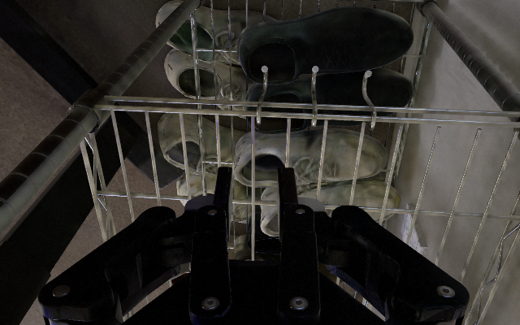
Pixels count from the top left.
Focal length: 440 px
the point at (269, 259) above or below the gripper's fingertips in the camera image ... below
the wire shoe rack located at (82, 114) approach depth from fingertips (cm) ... 14.4
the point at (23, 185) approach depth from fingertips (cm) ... 4.9
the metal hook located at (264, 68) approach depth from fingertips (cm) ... 19.0
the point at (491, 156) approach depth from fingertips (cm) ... 27.3
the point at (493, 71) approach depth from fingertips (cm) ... 24.8
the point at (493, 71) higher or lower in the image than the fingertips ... higher
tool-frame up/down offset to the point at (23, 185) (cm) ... 3.0 down
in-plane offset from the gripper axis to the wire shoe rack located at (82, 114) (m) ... 0.144 left, then 0.017 down
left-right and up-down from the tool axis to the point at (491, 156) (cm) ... 27.8 right, then 11.8 down
